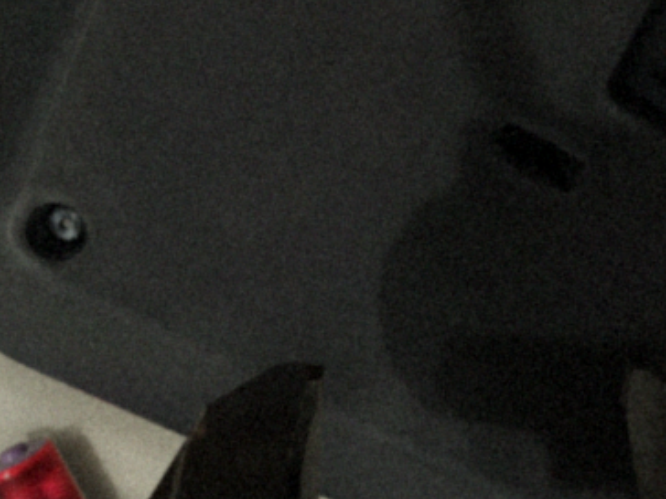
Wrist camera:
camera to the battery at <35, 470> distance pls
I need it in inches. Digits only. 5.8
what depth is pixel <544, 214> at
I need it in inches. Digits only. 4.9
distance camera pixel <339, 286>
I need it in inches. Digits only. 5.0
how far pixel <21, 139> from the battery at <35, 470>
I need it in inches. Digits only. 1.9
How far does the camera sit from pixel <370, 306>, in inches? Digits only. 5.0
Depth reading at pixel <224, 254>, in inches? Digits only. 5.0
